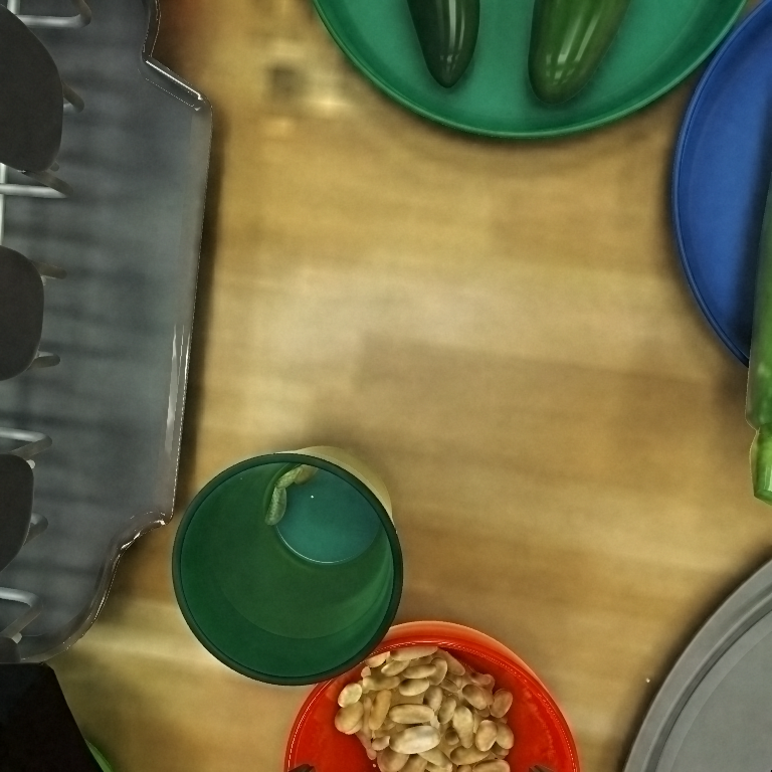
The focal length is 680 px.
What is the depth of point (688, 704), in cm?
29.4
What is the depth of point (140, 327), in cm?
28.4
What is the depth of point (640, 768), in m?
0.29
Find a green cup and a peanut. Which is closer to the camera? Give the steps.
Green cup: at (245, 612), depth ≈ 24.8 cm
Peanut: at (410, 742), depth ≈ 27.4 cm
Compare the depths: 24.8 < 27.4
Closer: green cup
